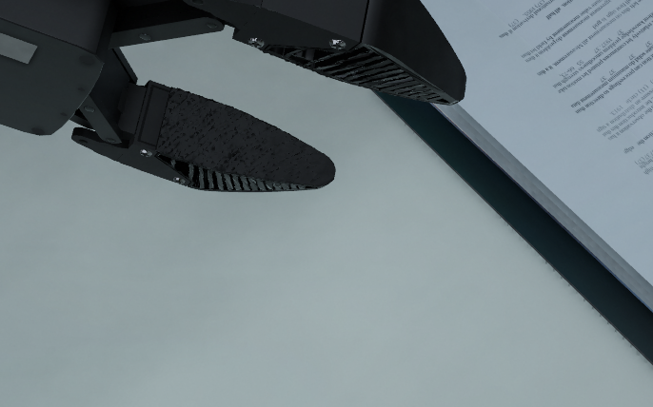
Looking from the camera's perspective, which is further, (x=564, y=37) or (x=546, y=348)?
(x=564, y=37)

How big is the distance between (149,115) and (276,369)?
0.161 m

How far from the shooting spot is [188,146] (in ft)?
1.454

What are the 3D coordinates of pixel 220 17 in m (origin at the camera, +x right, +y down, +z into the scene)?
(-0.030, -0.052, 0.336)

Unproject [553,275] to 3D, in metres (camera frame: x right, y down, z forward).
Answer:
(0.106, 0.033, 0.567)

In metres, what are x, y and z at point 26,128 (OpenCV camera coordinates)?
(-0.102, -0.025, 0.404)

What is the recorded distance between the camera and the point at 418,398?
54.1cm

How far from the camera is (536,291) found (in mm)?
563

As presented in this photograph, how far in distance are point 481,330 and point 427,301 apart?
0.028 m

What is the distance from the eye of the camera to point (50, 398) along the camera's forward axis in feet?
1.811

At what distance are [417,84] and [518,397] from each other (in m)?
0.224

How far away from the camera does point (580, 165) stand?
57.3 centimetres

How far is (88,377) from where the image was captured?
1.825 ft

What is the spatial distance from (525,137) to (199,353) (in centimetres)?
18.6

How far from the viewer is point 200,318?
1.861ft

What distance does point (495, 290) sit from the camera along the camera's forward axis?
56.5 centimetres

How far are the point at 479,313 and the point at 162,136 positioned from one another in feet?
0.632

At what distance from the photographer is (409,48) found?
0.350 meters

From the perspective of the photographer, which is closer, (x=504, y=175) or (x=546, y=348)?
(x=546, y=348)

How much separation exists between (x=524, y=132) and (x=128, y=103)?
0.725 ft
